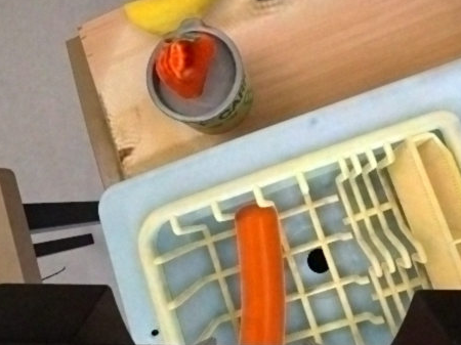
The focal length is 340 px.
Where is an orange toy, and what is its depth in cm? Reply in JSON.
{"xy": [258, 238], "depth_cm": 20.4}
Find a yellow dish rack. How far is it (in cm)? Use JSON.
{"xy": [432, 181], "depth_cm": 18.9}
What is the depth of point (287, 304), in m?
0.235
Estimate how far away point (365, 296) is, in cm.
22.7
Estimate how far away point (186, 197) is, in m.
0.189
